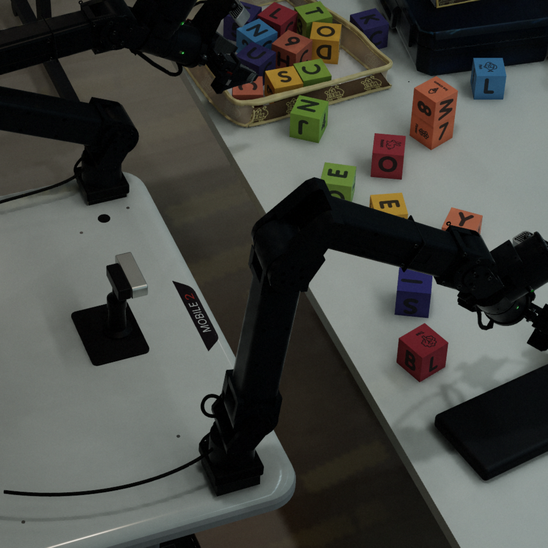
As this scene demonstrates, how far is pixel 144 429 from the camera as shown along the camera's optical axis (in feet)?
8.29

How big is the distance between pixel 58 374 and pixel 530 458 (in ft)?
2.17

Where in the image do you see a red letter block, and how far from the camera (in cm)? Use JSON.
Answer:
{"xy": [412, 349], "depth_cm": 258.1}

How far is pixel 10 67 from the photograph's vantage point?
2633mm

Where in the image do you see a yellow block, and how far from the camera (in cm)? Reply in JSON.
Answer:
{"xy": [327, 50], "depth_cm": 311.4}

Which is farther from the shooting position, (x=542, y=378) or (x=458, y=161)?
(x=458, y=161)

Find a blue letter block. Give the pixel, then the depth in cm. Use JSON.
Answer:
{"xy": [493, 83], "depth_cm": 305.2}

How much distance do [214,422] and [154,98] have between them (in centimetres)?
193.4

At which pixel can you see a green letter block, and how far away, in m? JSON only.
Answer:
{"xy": [307, 114], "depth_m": 2.955}

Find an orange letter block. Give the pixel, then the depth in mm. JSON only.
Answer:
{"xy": [433, 103], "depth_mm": 2913}

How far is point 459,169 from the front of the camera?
294.2 centimetres

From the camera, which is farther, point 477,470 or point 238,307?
point 238,307

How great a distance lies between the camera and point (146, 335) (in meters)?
2.65

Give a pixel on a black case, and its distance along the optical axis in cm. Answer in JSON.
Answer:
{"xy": [489, 446], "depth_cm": 248.8}

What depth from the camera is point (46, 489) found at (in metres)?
2.44

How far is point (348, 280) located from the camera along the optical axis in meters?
2.75

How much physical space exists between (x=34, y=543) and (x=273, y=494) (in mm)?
322

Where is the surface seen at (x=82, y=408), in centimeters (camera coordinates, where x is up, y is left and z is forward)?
(-18.4, 26.2, 254.9)

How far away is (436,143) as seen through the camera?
297.6 cm

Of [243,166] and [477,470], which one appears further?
[243,166]

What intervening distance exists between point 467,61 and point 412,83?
0.10 m

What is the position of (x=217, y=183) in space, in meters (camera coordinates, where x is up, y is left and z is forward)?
(0.196, 0.124, 4.047)

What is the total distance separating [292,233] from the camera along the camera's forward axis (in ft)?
7.26
